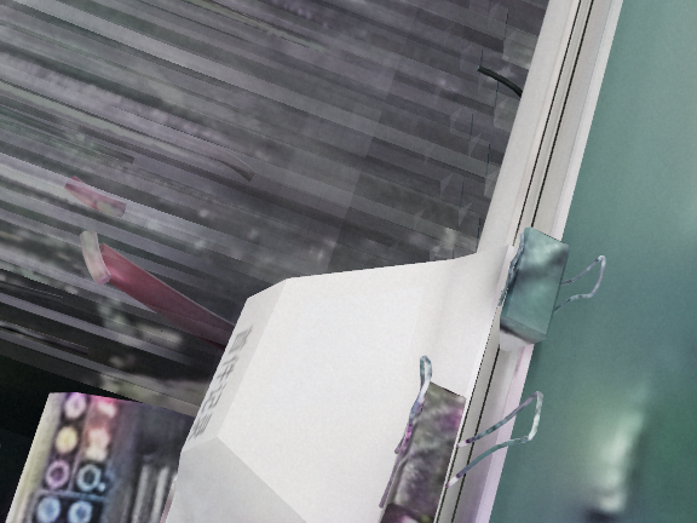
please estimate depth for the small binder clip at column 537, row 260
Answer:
69.3 cm
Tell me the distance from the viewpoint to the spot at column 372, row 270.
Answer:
71.7 cm
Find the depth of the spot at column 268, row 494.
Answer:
66.3 cm
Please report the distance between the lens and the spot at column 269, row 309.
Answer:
70.2 cm
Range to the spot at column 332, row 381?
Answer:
68.9 cm
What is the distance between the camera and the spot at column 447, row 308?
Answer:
71.1 cm
